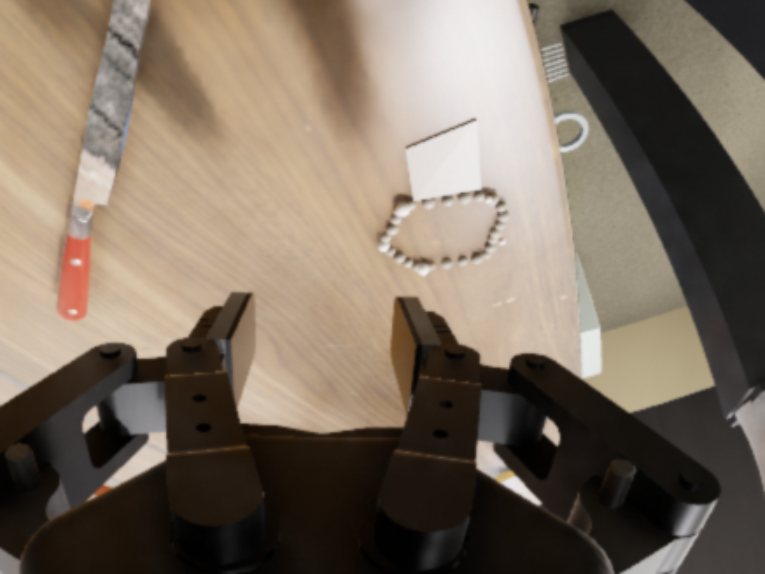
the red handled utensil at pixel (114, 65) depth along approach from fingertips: 2 cm
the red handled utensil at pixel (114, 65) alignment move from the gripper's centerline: left: 7 cm / up: 8 cm
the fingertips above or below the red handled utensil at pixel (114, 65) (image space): below
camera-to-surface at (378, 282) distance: 25 cm
